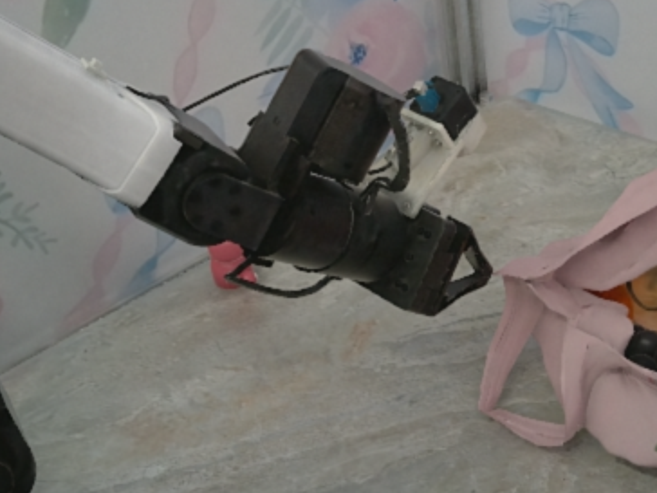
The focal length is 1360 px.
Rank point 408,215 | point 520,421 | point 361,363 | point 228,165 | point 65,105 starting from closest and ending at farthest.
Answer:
1. point 65,105
2. point 228,165
3. point 408,215
4. point 520,421
5. point 361,363

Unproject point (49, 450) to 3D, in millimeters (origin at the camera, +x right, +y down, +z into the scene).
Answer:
(-210, 153, 1034)

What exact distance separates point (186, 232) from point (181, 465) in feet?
0.871

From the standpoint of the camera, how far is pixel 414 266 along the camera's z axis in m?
0.890

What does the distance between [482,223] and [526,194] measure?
0.062 meters

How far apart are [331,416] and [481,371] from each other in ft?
0.396

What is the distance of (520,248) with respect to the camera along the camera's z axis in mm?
1187

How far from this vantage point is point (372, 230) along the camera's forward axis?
2.847ft

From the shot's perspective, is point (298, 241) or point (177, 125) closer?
point (177, 125)

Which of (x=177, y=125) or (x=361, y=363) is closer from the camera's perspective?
(x=177, y=125)

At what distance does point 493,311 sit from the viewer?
111.0cm

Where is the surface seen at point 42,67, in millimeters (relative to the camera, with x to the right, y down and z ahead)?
(-153, -95, 724)

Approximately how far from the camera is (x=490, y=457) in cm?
95.7

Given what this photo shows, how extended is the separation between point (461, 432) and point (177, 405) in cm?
22.5

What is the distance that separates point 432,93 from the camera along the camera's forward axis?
891 millimetres

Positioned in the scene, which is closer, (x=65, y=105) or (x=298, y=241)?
(x=65, y=105)

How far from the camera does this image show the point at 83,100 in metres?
0.741

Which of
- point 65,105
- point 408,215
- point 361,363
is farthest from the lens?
point 361,363

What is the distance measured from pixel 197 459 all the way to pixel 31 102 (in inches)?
14.30

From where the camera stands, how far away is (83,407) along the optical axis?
3.528ft

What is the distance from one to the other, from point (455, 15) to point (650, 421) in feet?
2.150

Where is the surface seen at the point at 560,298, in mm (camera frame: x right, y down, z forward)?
(163, 37, 959)

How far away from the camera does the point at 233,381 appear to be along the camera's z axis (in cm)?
107.6
